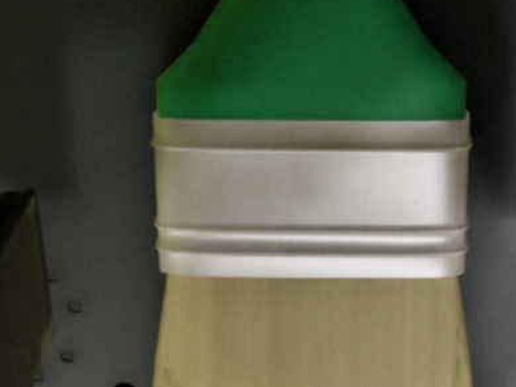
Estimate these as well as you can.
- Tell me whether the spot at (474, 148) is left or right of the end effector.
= right
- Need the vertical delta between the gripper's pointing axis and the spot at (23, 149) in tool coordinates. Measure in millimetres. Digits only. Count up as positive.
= +5
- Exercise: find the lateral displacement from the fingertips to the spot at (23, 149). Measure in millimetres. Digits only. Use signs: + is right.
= -50
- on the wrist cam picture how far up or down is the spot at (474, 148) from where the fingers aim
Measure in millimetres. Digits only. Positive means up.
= +5
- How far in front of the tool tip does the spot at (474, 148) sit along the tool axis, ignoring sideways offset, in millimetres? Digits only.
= 16
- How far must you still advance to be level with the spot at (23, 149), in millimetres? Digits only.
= 17
